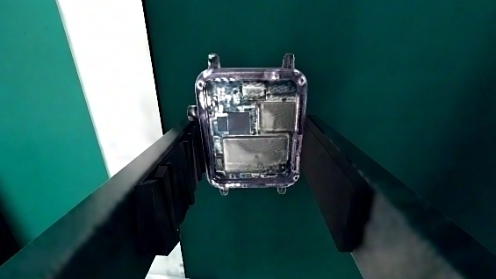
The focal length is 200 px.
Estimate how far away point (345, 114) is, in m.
0.115
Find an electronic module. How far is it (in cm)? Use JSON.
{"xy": [265, 119], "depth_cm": 7.5}
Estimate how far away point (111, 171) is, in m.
0.122
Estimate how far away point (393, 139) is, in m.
0.122
